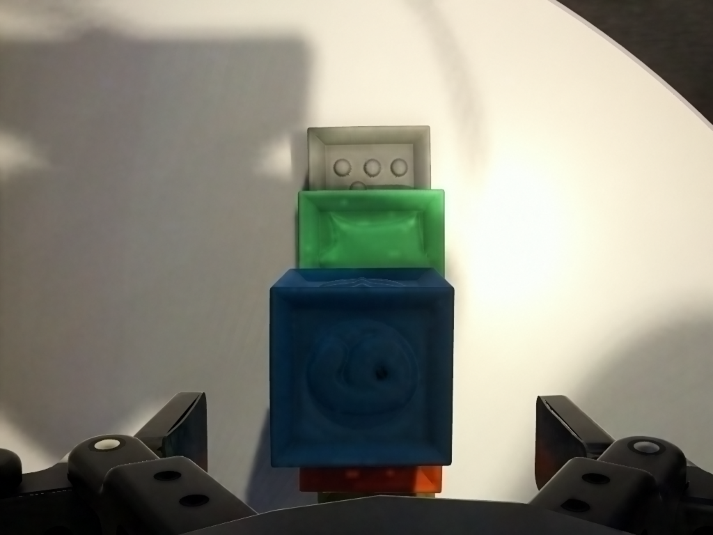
depth of the spot at pixel (281, 504)
In centimeters, please.
About 37.9 cm

depth of the dark blue block near (357, 381)
In centimeters, please.
About 21.0 cm

depth of the spot at pixel (586, 73)
In centimeters, please.
About 35.8 cm

depth of the spot at pixel (640, 102)
In centimeters, please.
About 35.9 cm

depth of the spot at pixel (237, 196)
In centimeters, please.
About 36.4 cm

depth of the spot at pixel (331, 31)
In centimeters, please.
About 35.6 cm

Is the spot at pixel (324, 405) nearer the camera than the spot at pixel (57, 143), or is it the reverse?
The spot at pixel (324, 405)

In three-dimensional space, how far apart are the spot at pixel (324, 405) and the spot at pixel (237, 196) (centimeters)?
About 17.8 cm

